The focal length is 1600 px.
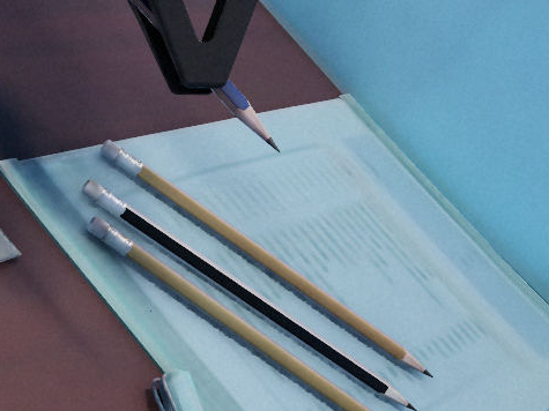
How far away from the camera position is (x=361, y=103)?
2.984 ft

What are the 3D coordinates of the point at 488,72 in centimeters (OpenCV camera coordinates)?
(11.6, -7.2, 87.0)

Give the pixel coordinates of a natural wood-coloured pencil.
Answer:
(112, 152)

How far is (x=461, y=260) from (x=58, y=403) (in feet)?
1.147

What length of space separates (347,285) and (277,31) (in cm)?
22.0

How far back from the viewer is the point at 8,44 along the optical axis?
69.3 centimetres

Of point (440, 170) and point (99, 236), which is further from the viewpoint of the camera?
point (440, 170)

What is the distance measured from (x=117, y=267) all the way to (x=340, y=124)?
0.895 feet

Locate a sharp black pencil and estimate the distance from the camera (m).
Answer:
(104, 200), 0.641 m

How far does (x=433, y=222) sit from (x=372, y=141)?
59mm

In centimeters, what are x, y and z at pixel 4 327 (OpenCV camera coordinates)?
(-9.4, 4.2, 55.2)

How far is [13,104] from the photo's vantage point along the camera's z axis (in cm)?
66.0

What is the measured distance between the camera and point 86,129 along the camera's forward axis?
0.686 meters

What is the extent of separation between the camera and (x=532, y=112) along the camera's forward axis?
86.2 cm

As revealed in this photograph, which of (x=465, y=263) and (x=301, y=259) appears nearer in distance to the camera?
(x=301, y=259)

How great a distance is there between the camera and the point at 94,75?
72.5 centimetres

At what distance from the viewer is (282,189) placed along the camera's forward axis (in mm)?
764

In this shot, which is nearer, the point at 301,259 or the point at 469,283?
the point at 301,259

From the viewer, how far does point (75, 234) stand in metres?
0.618
